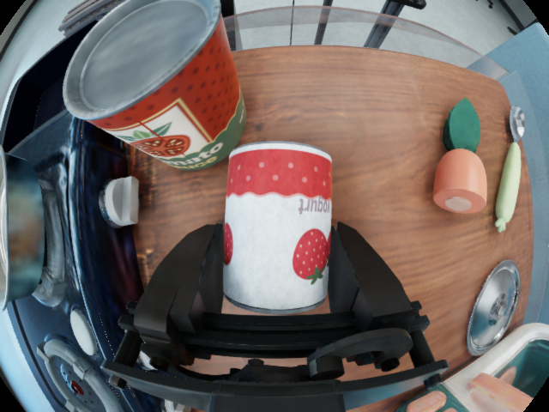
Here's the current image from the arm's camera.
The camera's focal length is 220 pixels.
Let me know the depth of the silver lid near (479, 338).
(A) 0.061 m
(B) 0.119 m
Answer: (B) 0.119 m
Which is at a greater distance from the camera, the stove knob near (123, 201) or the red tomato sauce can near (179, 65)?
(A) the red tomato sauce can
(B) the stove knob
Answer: (B) the stove knob
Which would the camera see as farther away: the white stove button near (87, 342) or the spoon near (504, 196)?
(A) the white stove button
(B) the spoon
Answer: (B) the spoon
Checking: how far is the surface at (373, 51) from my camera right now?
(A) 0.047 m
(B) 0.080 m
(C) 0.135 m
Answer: (C) 0.135 m
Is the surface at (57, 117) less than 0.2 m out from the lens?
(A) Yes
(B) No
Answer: (A) Yes
